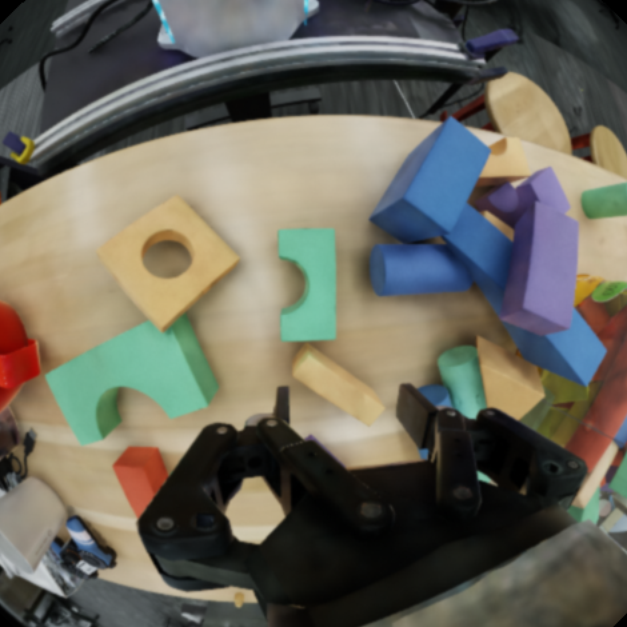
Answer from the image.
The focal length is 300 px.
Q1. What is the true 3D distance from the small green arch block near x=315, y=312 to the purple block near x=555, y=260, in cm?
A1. roughly 16.0 cm

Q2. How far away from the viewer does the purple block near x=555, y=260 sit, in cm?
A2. The depth is 13.4 cm.

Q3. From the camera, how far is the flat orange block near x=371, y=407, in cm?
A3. I'd say 21.0 cm.

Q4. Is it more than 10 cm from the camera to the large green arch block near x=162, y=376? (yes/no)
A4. yes

